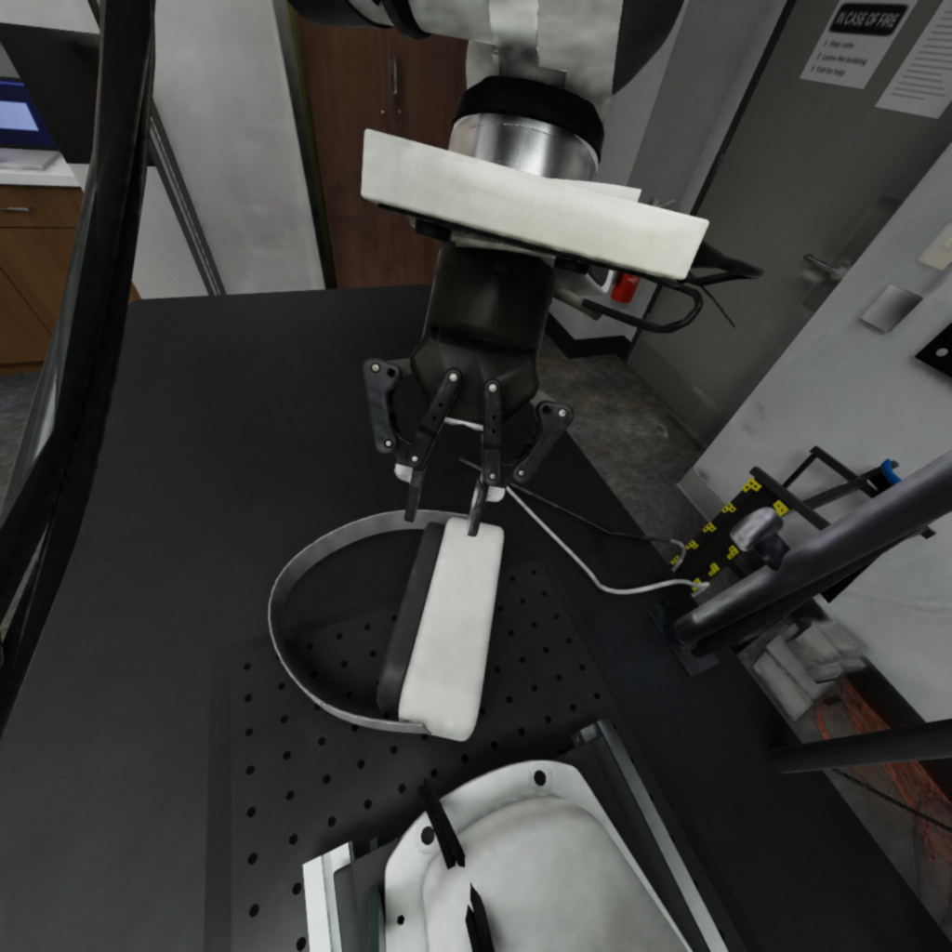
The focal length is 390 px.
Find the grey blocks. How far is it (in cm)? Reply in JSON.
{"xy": [816, 650], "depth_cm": 143.3}
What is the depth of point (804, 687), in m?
1.394
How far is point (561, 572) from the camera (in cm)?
44.1
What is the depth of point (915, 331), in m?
1.113
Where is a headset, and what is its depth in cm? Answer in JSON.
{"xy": [454, 583], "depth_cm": 32.2}
